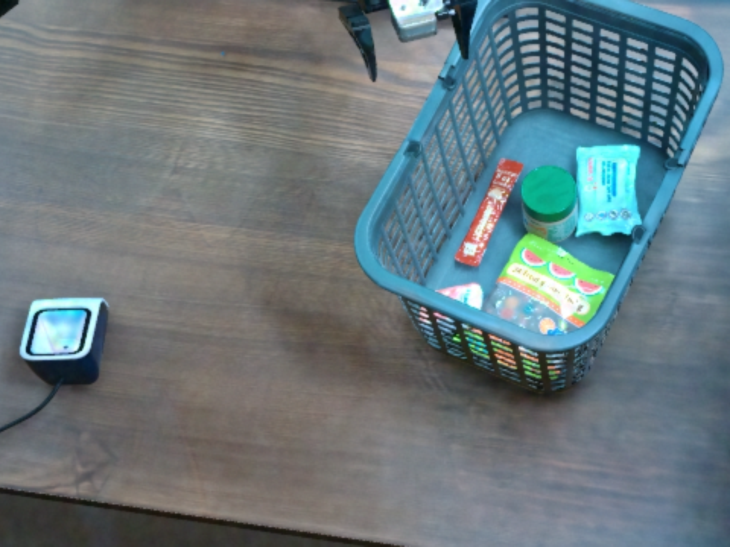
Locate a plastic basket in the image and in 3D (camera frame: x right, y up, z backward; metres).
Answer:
[537,125], at (0.220, 0.189, -2.438)

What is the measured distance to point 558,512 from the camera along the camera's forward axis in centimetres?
224.2

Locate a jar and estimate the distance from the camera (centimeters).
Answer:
[561, 225], 232.0 centimeters

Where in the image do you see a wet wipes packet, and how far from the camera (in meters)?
(612, 208), 2.339 meters

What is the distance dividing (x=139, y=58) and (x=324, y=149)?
0.30m

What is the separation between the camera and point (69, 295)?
96.14 inches

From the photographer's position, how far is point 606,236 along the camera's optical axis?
2360 mm

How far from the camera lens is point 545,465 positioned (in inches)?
89.34

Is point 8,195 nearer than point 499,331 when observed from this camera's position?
No

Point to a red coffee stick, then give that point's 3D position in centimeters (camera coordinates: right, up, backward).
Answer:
(475, 234), at (13.6, 4.8, -236.4)

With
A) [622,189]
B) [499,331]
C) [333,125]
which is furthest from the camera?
[333,125]

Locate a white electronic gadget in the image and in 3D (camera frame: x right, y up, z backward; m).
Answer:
(75, 333), at (-0.361, -0.075, -2.370)

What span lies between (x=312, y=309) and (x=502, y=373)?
26.2 cm

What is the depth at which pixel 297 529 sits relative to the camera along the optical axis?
7.451 feet

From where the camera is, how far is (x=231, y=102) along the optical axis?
2.54 meters

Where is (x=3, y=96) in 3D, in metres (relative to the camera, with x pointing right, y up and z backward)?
(-0.491, 0.241, -2.585)

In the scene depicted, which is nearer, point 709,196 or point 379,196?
point 379,196

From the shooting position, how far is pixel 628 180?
235.2 cm

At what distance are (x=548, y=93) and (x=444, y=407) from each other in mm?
420

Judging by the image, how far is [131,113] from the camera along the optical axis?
254.9cm

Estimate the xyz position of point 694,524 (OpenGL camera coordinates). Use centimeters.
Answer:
(38.1, -29.2, -221.7)

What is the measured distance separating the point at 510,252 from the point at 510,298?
85 millimetres
